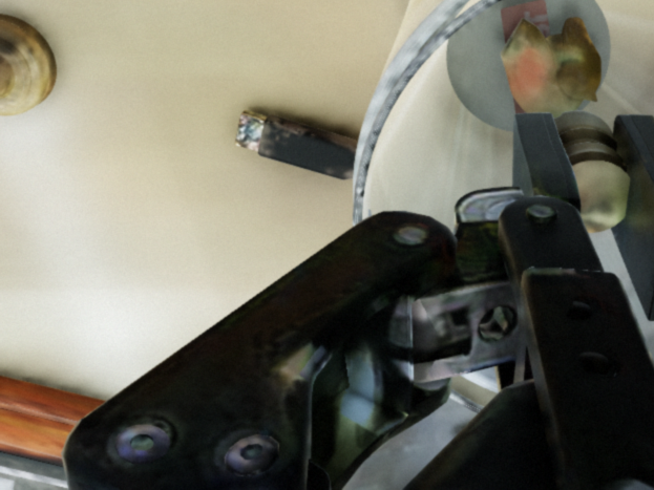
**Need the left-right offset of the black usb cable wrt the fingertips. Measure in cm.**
left 8.2

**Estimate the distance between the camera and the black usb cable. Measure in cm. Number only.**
28.3

